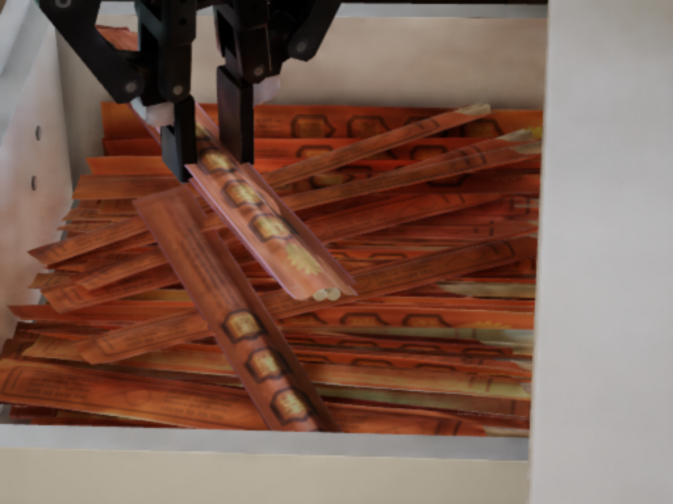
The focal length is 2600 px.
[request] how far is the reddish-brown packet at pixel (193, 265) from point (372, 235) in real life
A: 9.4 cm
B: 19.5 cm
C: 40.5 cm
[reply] A: 9.4 cm
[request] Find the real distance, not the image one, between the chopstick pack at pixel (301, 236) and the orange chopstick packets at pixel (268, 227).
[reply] 1.3 cm
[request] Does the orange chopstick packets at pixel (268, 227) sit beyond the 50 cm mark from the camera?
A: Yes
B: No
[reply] A: Yes
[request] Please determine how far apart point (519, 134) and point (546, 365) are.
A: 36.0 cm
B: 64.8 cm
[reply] A: 36.0 cm
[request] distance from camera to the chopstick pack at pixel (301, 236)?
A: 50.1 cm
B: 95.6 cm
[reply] B: 95.6 cm
